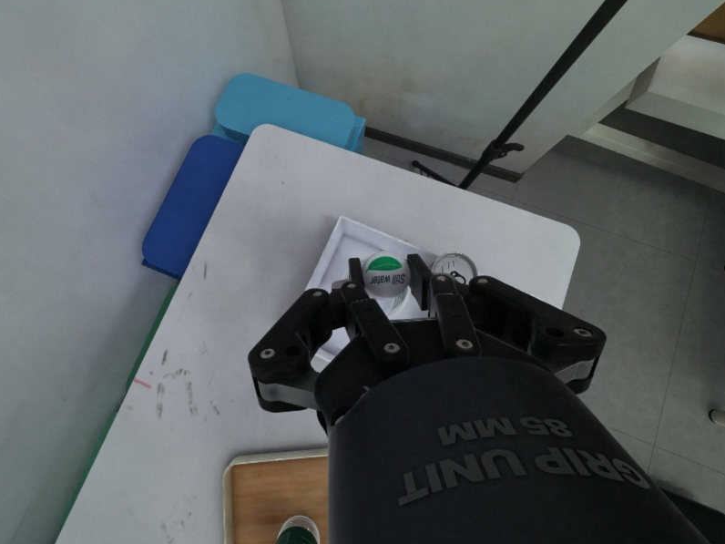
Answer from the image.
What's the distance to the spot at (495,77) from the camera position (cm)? 76.5
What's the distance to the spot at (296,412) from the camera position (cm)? 46.9
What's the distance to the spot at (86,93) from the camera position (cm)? 36.3
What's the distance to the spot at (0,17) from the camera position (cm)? 26.1
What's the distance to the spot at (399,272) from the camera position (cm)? 19.9
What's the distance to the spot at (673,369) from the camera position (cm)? 106.1
